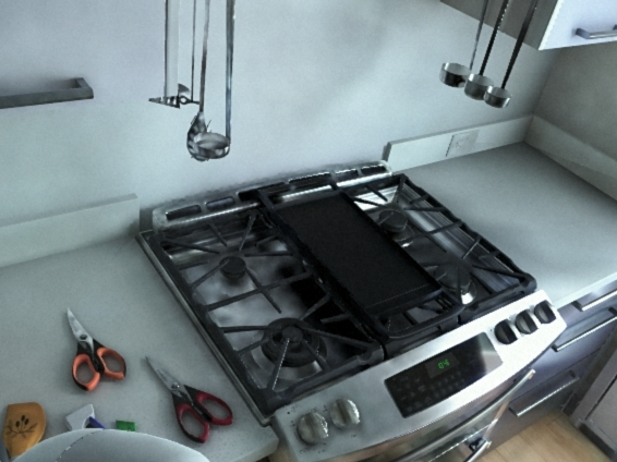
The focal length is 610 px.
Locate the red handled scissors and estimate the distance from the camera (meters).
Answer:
[168, 379], 1.108 meters

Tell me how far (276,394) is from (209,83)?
682 mm

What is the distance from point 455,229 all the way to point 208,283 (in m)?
0.686

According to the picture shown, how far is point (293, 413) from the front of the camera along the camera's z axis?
1.063 metres

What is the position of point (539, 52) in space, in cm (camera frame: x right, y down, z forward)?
(74.1, -57.2, 195.1)

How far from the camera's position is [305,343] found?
1179 mm

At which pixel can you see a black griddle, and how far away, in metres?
(379, 269), 1.361 metres

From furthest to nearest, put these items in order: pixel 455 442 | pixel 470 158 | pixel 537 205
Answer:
pixel 470 158
pixel 537 205
pixel 455 442

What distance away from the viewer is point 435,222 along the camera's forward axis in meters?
1.674

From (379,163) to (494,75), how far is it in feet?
1.608

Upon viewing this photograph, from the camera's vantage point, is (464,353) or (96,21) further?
(464,353)

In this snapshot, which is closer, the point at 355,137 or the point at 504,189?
the point at 355,137

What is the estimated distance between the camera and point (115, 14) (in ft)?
2.644

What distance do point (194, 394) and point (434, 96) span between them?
1137 millimetres

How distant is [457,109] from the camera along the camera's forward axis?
6.179 ft

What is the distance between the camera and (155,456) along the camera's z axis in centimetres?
41.7

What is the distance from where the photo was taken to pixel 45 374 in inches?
42.76

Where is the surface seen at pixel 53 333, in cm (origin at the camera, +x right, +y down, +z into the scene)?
(-48.3, 19.6, 116.1)

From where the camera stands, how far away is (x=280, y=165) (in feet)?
5.236
